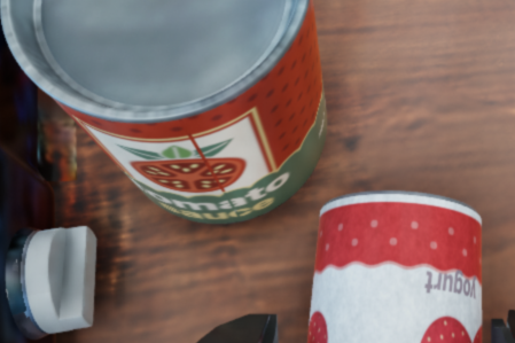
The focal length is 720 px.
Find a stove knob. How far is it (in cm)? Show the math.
Location: (61, 303)
Opposite edges: (60, 228), (60, 332)
Size in pixels = 332 - 228 = 104 px
Real size: about 2.7 cm
Depth = focal length * real size / size in pixels = 720 * 2.7 / 104 = 18.7 cm
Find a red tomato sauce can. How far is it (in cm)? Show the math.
Location: (181, 104)
Opposite edges: (18, 63), (316, 32)
Size in pixels = sqrt((316 - 18)^2 + (63 - 32)^2) = 300 px
Real size: about 6.2 cm
Depth = focal length * real size / size in pixels = 720 * 6.2 / 300 = 14.9 cm
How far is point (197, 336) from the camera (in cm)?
20.7
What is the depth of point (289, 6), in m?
0.159
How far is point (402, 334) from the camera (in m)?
0.164
